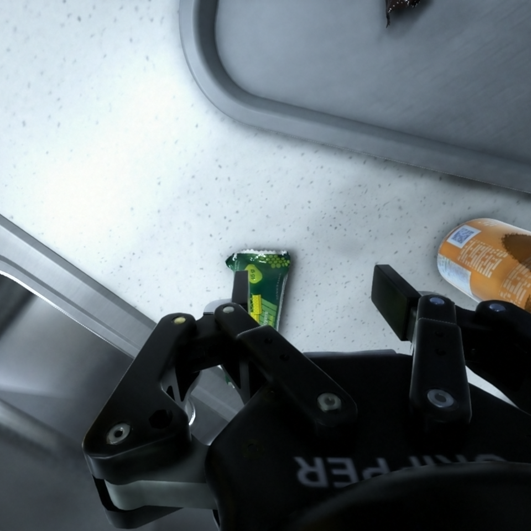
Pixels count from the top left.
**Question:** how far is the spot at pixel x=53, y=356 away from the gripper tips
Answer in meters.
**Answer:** 0.444 m

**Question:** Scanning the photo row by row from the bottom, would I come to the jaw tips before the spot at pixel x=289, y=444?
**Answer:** no

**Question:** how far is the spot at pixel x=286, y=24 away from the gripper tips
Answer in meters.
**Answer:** 0.166 m

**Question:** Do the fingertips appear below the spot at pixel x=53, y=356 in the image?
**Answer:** no

